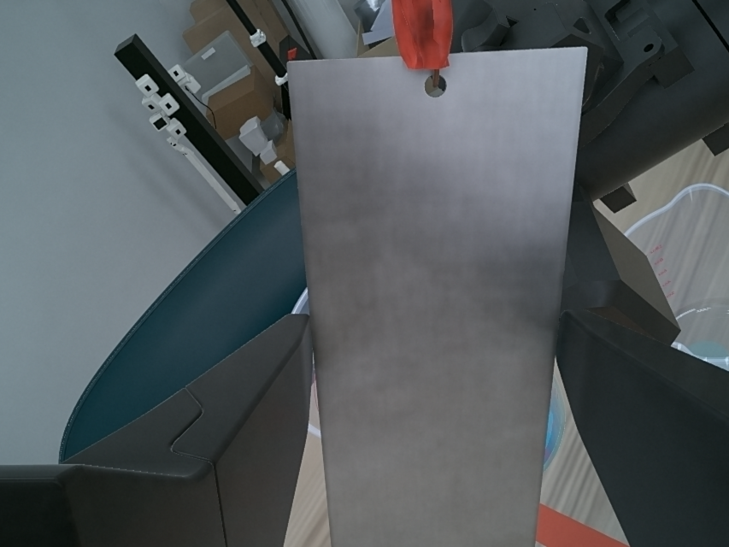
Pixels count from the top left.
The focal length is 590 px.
Between the silver metal plate at (455, 261) and pixel (232, 268), what's the distance? (Unit: centimetres)
Answer: 49 centimeters
what depth is pixel (564, 436) at
(Unit: centimetres)
Answer: 36 centimeters
Distance of pixel (232, 268) from the lens? (Unit: centimetres)
Answer: 56 centimeters
the depth at the silver metal plate at (455, 261)? (Unit: centimetres)
Answer: 10 centimeters
